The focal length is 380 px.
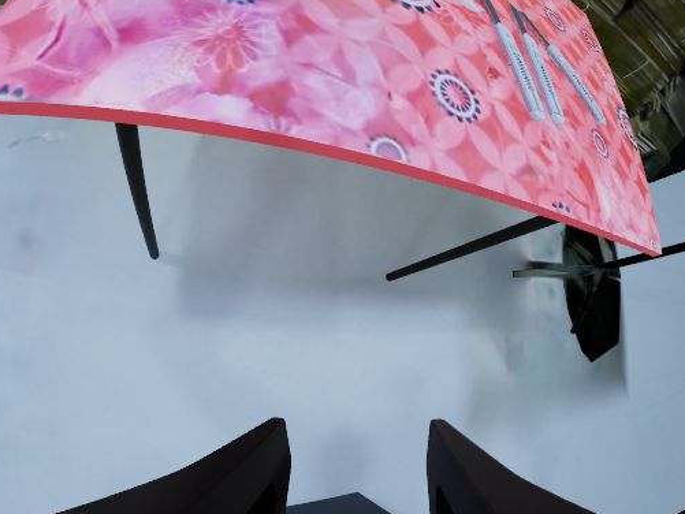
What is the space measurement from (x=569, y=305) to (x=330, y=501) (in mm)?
1299

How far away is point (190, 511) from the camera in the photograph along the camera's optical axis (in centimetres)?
3.5

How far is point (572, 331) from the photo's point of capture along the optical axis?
1.461 metres

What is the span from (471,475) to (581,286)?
1.866 meters

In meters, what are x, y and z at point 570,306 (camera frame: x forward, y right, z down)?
(1.485, 1.018, 0.217)

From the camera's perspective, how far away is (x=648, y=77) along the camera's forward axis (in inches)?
42.45

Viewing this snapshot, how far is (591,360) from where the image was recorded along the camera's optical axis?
1.491m

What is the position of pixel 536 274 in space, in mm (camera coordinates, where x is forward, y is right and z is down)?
(1334, 743, 61)

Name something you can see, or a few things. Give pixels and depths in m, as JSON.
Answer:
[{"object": "black stand", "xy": [527, 272], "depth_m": 1.346}, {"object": "light gray utility knife", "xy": [553, 51], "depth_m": 0.462}]

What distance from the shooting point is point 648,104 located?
1.209 meters

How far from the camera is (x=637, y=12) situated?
0.829 m

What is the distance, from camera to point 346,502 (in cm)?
85.3

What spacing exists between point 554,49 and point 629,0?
903mm

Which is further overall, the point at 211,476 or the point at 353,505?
the point at 353,505

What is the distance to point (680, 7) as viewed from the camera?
723 millimetres

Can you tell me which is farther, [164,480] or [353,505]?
[353,505]

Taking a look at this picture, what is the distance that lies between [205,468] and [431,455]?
4.6cm
